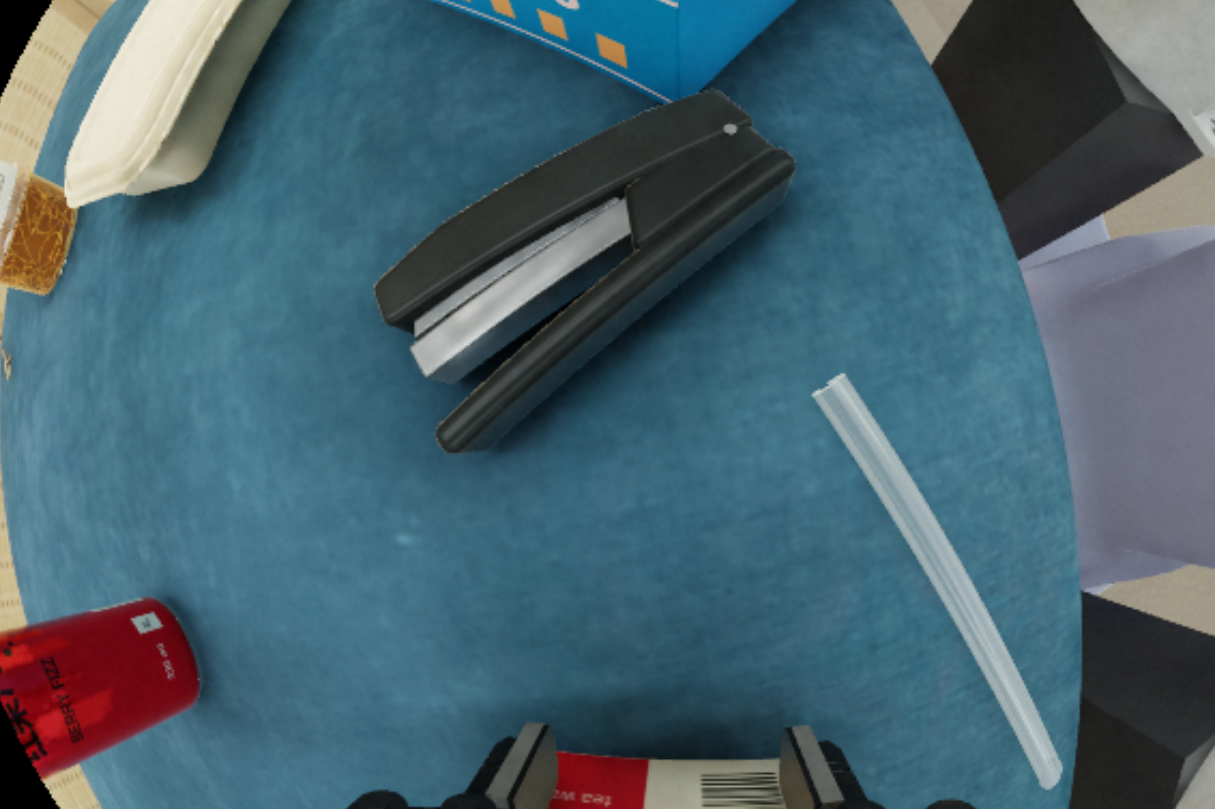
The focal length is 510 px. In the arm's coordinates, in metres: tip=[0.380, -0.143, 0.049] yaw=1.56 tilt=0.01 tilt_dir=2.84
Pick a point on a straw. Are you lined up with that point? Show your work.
Straw: pixel (900, 505)
Spot straight below the gripper: (669, 720)
Offset right in the image ~ 0.066 m
Offset up in the image ~ 0.070 m
Image right, in the arm's axes = (cos(yaw), sin(yaw)) = (cos(1.56), sin(1.56)) = (0.011, 1.000)
Image up, in the arm's axes = (-sin(yaw), cos(yaw)) = (-1.000, 0.011)
Move = offset right * image right + offset up * image up = 0.066 * (0.011, 1.000) + 0.070 * (-1.000, 0.011) = (-0.069, 0.067) m
New position = tip + move = (0.380, -0.143) + (-0.069, 0.067) = (0.311, -0.076) m
Distance to move = sqrt((-0.069)**2 + 0.067**2) = 0.096 m
Lined up (within 0.02 m)? 0.096 >= 0.02, so no
